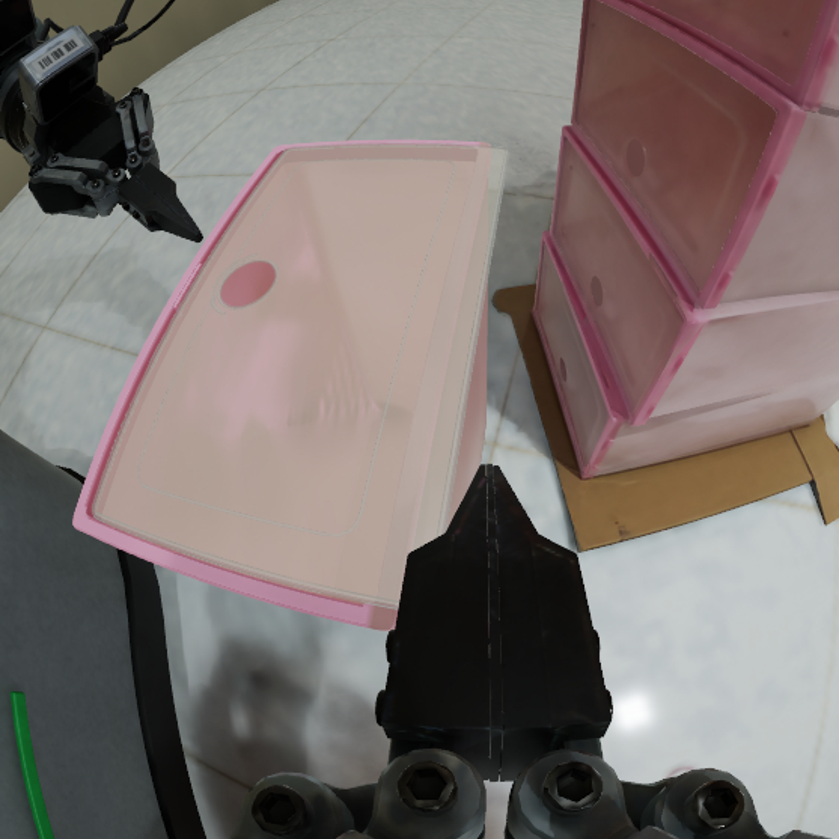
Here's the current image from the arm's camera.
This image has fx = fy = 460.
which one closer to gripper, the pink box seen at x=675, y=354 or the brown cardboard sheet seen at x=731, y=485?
The pink box.
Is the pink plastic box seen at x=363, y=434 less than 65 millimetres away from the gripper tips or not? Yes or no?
Yes.
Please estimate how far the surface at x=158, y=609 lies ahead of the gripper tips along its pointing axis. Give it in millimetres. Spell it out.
One hundred four millimetres.
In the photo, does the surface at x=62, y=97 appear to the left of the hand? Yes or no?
Yes.
